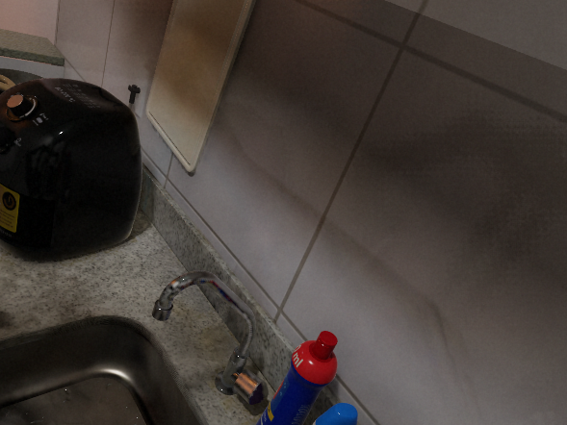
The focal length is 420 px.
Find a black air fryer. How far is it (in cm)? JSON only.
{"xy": [92, 147], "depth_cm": 76.1}
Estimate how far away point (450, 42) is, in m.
0.490
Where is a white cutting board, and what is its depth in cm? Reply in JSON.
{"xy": [178, 88], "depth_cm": 91.4}
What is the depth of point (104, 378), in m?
0.808
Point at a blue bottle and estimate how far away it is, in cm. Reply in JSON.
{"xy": [299, 381], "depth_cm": 56.4}
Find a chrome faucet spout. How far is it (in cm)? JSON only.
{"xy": [178, 283], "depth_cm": 51.2}
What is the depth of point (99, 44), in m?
1.227
